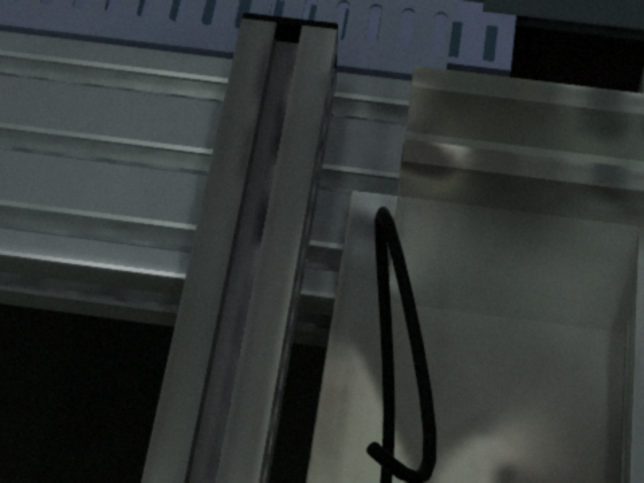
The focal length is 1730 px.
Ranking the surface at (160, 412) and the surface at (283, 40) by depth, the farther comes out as the surface at (283, 40).
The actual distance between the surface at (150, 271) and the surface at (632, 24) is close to 18.6 cm.
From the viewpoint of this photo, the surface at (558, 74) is 64.3 cm away.
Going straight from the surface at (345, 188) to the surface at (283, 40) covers 5.1 cm.
